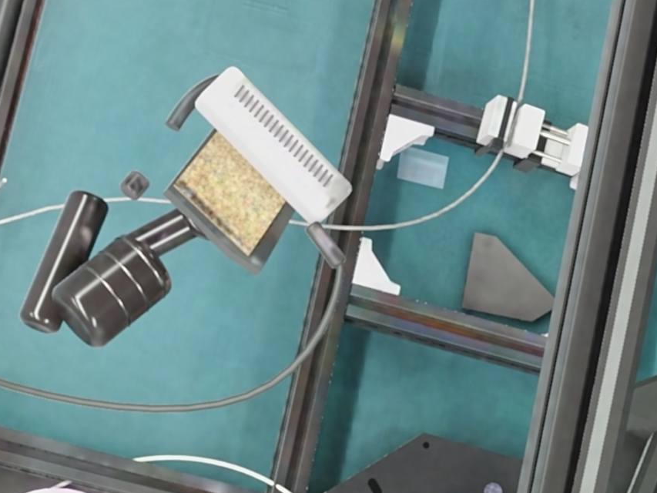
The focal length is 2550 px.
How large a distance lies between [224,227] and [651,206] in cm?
58.2

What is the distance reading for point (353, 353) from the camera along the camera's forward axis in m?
1.515

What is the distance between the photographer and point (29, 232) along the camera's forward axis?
1479mm

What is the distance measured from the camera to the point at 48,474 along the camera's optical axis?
1436 millimetres

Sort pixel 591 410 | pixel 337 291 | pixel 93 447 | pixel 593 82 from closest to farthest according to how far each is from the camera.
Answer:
pixel 591 410, pixel 337 291, pixel 93 447, pixel 593 82

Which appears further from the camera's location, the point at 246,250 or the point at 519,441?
the point at 519,441

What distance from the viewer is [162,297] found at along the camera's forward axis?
49.86 inches

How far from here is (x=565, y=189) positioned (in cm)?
157.2

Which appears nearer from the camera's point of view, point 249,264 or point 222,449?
point 249,264

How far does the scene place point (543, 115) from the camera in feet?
4.950

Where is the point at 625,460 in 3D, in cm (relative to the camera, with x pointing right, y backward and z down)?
(12.3, -106.1, 8.9)

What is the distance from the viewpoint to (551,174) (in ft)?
5.155

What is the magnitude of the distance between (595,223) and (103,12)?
2.839 feet

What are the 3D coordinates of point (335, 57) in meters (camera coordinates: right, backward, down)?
(0.004, -1.550, -0.115)

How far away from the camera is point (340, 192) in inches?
48.79

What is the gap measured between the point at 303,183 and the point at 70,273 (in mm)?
129

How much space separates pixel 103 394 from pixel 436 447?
194 millimetres
